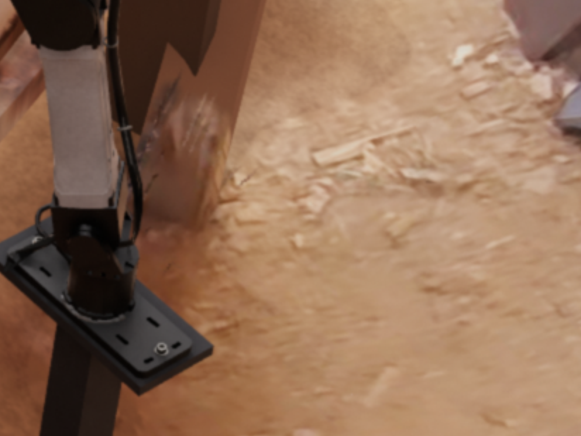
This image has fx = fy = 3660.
**Would you say the point at (3, 34) sits under 2 m away from the camera?**
no

**Between the point at (103, 177) and the point at (3, 34), what's the distance? Round it.**
0.4 m

**Estimate the camera's range to the point at (48, 6). Round it.**
3.2 m

**If I'm looking through this camera, how far away is the point at (103, 223)? Round it.**
3.4 m

**Let me know the depth of the point at (109, 179). Round it.**
3.3 m

**How far off is the point at (90, 397) from whoever took this picture? Round it.**
3.5 m

**the depth at the point at (138, 194)? Round it.**
3.3 m

**What's the 3D distance the point at (138, 194) to the point at (90, 397)? Round it.**
0.3 m

